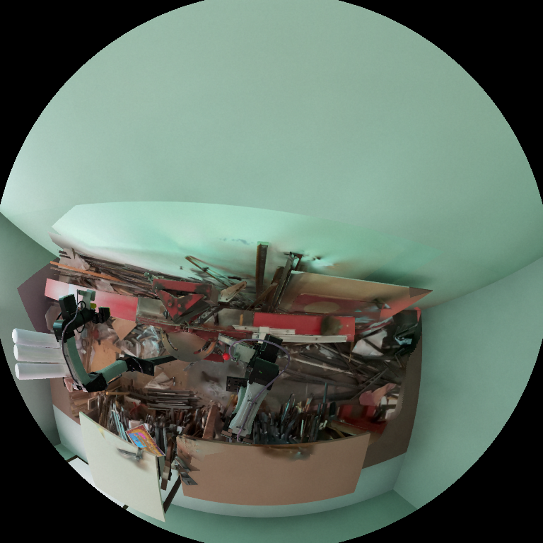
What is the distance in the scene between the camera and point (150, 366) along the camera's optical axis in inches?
31.50

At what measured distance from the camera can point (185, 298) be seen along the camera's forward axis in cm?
76.2

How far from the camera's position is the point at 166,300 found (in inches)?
29.42

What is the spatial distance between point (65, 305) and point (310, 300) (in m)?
1.250

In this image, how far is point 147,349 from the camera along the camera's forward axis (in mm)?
1576

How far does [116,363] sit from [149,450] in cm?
99.2

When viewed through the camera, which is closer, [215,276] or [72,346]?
[72,346]

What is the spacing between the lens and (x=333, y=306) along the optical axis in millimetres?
1242

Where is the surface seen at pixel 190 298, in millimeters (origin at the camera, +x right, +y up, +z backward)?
(-344, -113, -764)

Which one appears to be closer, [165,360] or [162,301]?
[162,301]

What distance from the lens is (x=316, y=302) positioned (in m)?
1.204

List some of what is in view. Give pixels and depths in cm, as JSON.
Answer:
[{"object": "printed poster", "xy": [152, 448], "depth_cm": 81.2}, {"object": "long brown strip", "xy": [260, 262], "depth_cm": 102.1}]

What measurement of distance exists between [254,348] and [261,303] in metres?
1.124

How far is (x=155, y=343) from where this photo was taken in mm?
1597

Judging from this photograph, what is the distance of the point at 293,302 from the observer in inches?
49.41

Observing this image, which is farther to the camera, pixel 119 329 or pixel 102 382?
pixel 119 329

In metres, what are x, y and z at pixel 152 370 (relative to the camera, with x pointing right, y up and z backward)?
(-0.638, -0.532, -0.798)

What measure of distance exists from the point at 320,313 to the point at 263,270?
0.602 meters
